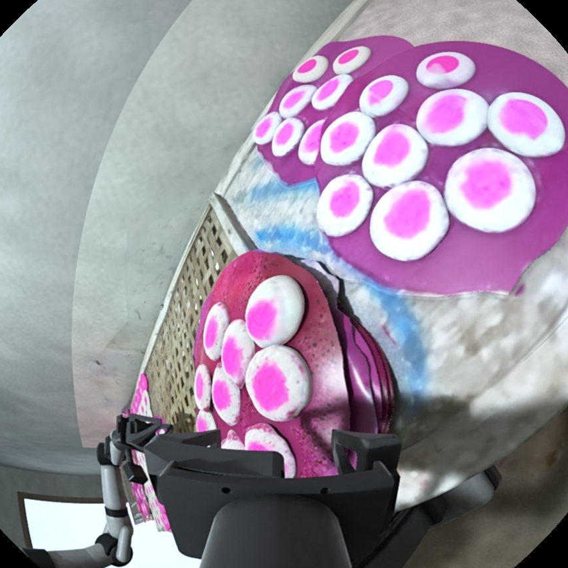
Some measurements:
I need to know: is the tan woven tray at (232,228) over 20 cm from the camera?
yes
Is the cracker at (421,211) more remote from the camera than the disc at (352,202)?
no
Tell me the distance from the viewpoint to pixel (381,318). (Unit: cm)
approx. 24.4 cm
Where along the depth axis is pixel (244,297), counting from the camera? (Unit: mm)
approx. 336 mm
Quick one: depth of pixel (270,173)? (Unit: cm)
approx. 43.9 cm
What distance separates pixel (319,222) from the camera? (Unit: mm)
approx. 319 mm
